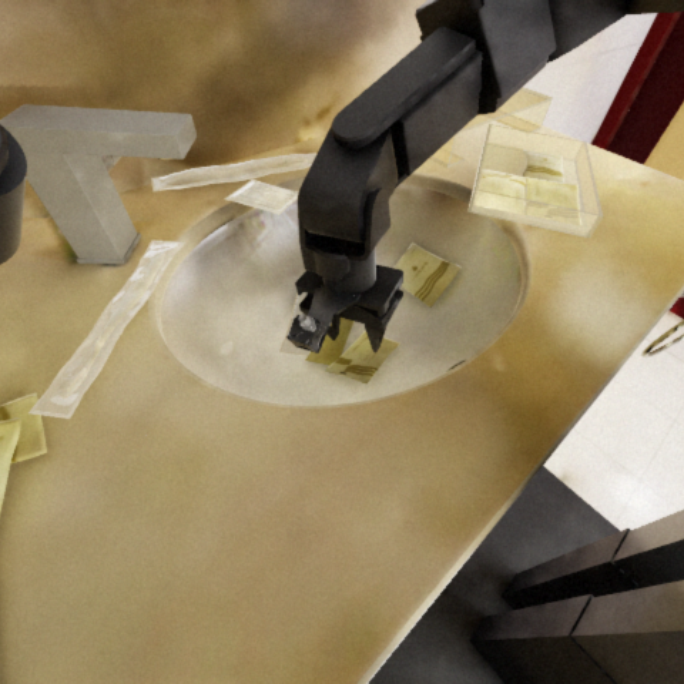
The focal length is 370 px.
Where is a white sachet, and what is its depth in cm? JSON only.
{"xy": [280, 198], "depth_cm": 45.6}
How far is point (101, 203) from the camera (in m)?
0.334
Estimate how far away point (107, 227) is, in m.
0.342
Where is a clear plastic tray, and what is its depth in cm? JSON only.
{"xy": [496, 146], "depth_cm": 60.9}
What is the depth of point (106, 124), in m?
0.284
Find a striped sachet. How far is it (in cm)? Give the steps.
Pixel: (428, 284)
Endpoints: (409, 291), (436, 256)
Apparent span = sqrt((436 - 409)**2 + (291 - 256)**2) = 44 px
Physical span ~ 6.9 cm
Depth = focal length * physical span / apparent span = 370 * 6.9 / 44 = 58.0 cm
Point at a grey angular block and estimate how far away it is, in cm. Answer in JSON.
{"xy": [50, 133], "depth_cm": 27.5}
